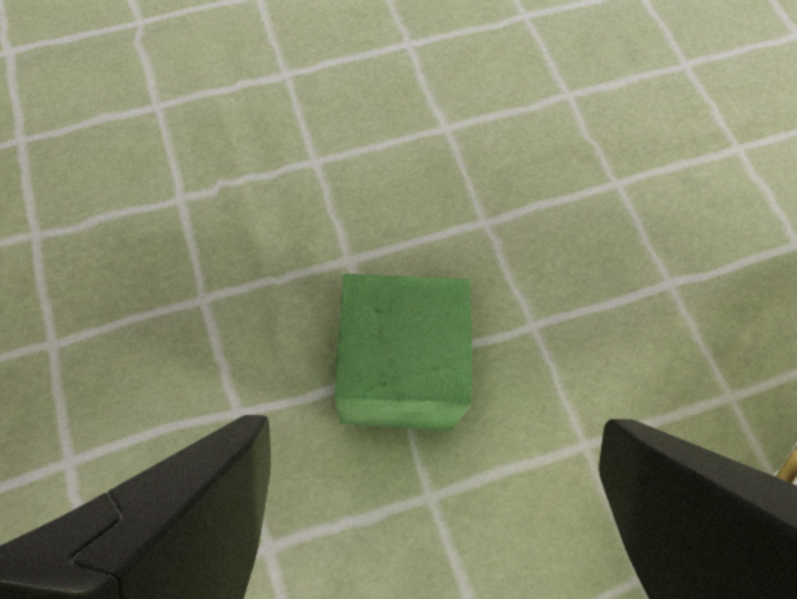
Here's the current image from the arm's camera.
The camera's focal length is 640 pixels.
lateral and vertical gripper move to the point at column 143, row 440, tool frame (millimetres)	left: 76 and down: 36
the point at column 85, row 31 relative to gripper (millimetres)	left: 116, up: 83 and forward: 164
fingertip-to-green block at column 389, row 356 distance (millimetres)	55
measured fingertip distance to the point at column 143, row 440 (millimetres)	109
